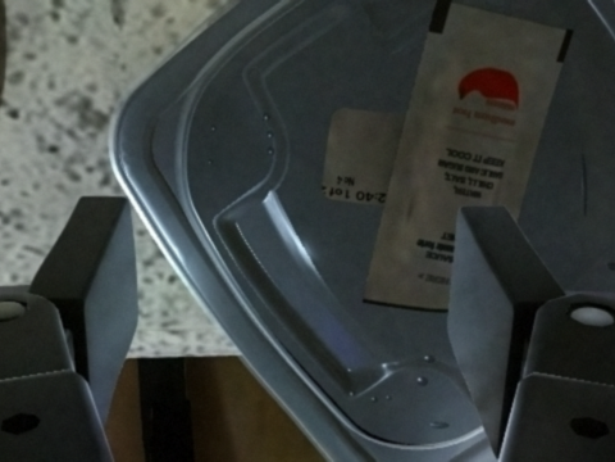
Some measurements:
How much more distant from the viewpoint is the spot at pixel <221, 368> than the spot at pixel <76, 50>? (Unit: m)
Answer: 0.939 m
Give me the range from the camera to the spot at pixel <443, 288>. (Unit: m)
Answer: 0.250 m
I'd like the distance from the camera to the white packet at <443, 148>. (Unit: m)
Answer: 0.241 m
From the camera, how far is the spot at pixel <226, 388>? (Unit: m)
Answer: 1.239 m
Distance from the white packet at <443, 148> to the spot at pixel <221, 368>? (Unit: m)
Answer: 1.026 m
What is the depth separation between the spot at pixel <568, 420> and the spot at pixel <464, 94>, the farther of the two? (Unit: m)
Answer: 0.168 m
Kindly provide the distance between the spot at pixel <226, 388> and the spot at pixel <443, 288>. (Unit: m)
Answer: 1.021 m
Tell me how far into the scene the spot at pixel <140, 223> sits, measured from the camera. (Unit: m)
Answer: 0.308 m
